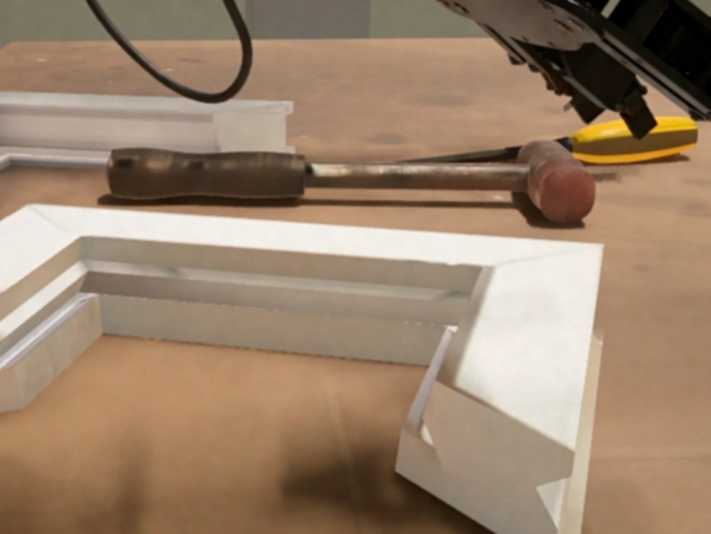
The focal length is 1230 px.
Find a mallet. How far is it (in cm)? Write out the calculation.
Position in the image: (563, 188)
Endpoints: (109, 156), (595, 183)
Size in pixels = sqrt((595 - 109)**2 + (183 - 156)**2) = 487 px
Real size ~ 26.6 cm
Depth = focal length * real size / size in pixels = 1230 * 26.6 / 487 = 67.2 cm
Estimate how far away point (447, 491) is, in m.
0.373
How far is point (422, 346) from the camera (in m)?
0.474
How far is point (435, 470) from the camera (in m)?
0.375
